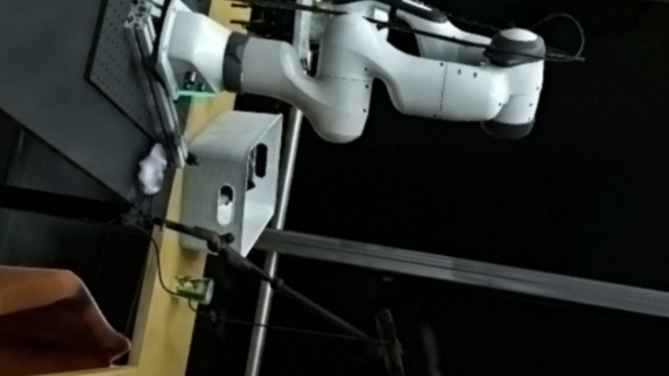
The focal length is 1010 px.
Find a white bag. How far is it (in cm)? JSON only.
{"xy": [149, 182], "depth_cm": 202.6}
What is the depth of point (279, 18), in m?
2.305
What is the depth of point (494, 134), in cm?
197.1
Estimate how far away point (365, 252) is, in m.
2.749
